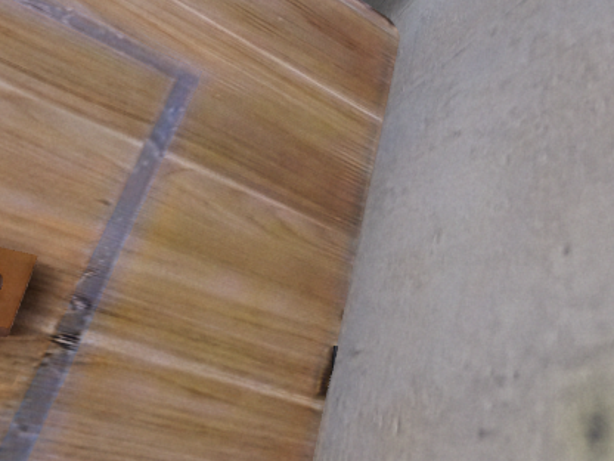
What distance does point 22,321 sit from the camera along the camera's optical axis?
0.442 meters

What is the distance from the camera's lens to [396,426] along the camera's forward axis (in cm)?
41.3

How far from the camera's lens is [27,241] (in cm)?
45.9

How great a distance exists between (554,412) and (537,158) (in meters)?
0.181

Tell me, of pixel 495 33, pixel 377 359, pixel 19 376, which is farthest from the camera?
pixel 495 33

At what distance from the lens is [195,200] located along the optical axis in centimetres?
53.0

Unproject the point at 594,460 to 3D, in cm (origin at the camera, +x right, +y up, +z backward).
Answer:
(14.2, -11.3, -25.9)

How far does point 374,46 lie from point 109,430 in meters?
0.529

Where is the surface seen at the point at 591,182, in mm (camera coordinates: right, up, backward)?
(182, 30, -325)

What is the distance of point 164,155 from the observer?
0.530m

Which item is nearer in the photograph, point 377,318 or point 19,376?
point 19,376

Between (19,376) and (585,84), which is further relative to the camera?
(19,376)

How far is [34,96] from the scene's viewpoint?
1.627ft

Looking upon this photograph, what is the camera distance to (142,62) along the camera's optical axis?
0.551 metres

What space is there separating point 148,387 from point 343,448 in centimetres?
16.3

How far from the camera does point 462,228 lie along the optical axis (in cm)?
43.2

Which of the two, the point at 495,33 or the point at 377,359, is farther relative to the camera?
the point at 495,33

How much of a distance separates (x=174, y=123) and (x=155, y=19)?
0.387ft

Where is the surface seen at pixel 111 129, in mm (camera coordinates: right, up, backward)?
(-171, 93, -516)

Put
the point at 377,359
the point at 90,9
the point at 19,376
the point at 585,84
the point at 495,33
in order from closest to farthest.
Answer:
the point at 585,84
the point at 19,376
the point at 377,359
the point at 495,33
the point at 90,9

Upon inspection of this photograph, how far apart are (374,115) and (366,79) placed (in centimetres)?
5.4

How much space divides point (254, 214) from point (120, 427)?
0.694ft

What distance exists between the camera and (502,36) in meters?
0.494
